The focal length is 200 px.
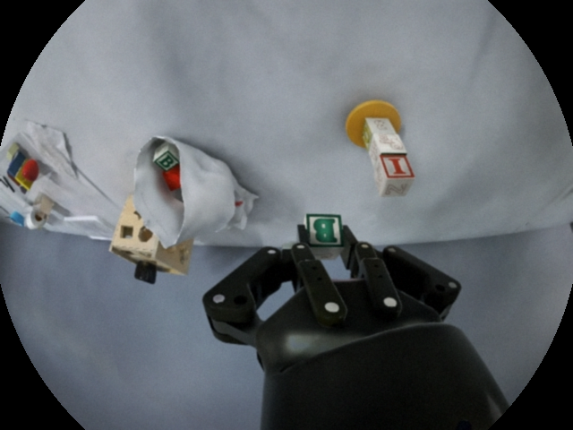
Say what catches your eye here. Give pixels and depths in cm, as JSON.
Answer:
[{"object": "alphabet block", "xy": [397, 171], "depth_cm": 16.3}, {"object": "white bag", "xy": [217, 192], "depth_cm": 25.8}, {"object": "crumpled white paper", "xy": [63, 159], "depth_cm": 24.2}, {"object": "yellow-orange disc", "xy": [358, 123], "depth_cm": 21.2}]

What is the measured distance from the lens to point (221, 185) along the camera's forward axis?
0.267 meters

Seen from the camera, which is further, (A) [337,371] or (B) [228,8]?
(B) [228,8]

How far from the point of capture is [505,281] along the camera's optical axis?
47.7 cm

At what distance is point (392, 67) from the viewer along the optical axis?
159mm

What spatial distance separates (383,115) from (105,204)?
0.674 meters

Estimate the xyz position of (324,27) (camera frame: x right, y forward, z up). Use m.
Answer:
(0.036, 0.131, 0.177)

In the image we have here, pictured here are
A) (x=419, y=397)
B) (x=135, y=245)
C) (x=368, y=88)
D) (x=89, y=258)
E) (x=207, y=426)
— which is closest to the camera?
(x=419, y=397)

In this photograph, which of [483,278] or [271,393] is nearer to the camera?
[271,393]

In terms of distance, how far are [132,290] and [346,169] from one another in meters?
0.791

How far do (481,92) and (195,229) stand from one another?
16.86 inches

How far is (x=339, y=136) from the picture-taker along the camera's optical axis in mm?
256

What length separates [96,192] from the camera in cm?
36.2

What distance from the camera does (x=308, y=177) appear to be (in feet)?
1.105

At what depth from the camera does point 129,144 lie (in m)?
0.251

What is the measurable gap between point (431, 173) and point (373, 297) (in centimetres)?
34.1

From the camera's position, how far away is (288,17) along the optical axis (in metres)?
0.124

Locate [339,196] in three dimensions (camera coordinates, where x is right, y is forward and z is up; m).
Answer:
(0.103, 0.383, 0.036)
